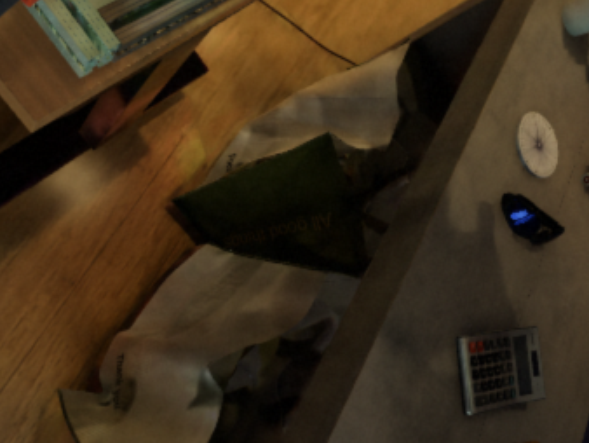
[INFO] more distant of the grey calculator near column 483, row 372 / the white round disc near column 544, row 156: the white round disc
[INFO] range to the pale blue paper cup near column 582, row 14: 97.1 centimetres
[INFO] camera-to-spot at column 178, row 346 distance: 100.8 centimetres
[INFO] the spot at column 68, row 77 distance from viewpoint: 52.5 centimetres
[INFO] the spot at column 155, row 313 depth from viewpoint: 120.6 centimetres
[INFO] distance from camera to the spot at column 13, row 152: 103.6 centimetres
[INFO] the spot at column 237, row 328 depth (from camera): 100.0 centimetres
[INFO] true distance the grey calculator near column 483, row 372 to the spot at column 237, row 328: 44.9 centimetres
